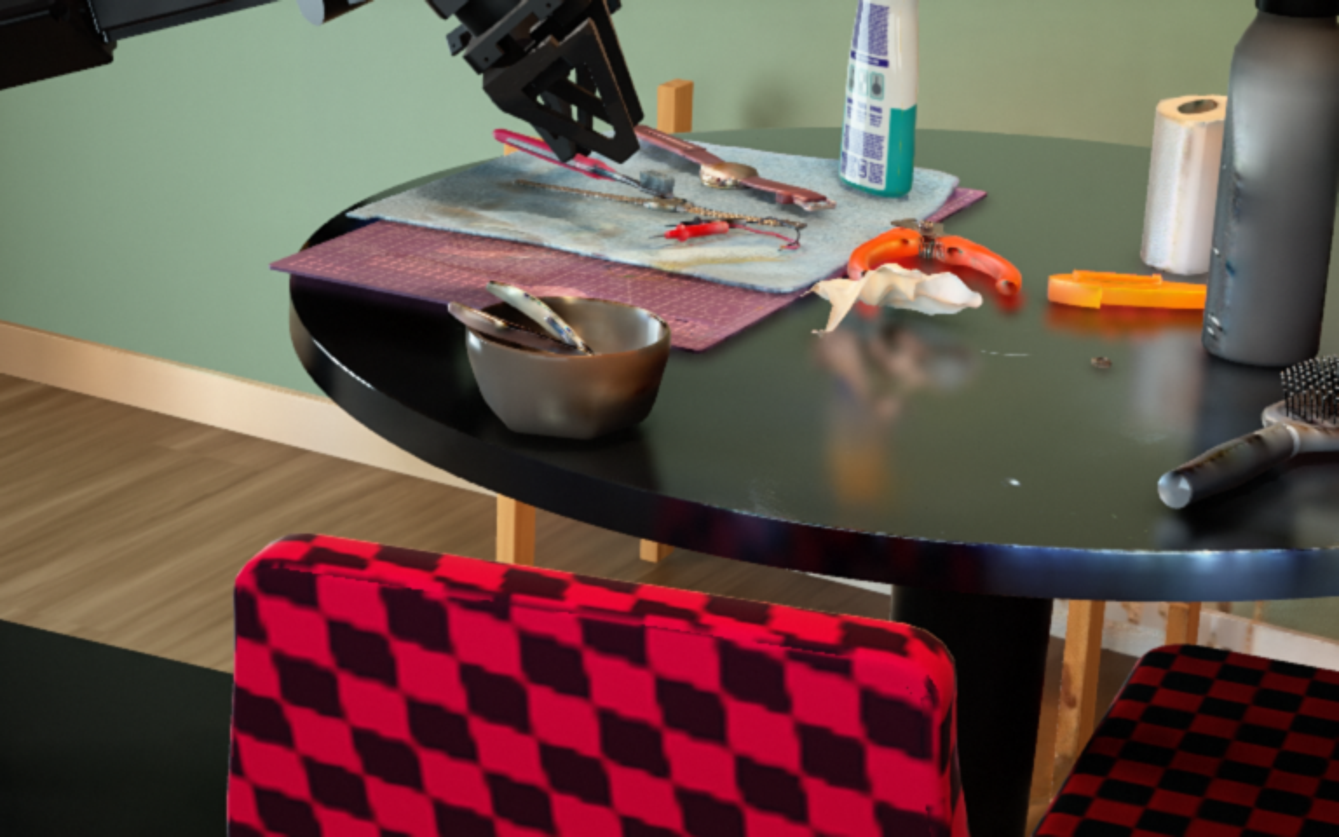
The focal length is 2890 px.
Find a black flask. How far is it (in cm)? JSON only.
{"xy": [1282, 246], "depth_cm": 165.2}
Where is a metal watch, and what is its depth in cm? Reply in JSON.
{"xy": [675, 206], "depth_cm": 192.0}
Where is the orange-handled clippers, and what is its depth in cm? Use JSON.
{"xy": [959, 251], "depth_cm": 185.0}
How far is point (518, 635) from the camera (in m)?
1.22
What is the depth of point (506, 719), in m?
1.24
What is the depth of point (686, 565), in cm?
338.0
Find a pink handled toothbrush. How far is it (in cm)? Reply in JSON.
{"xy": [661, 182], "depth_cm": 179.5}
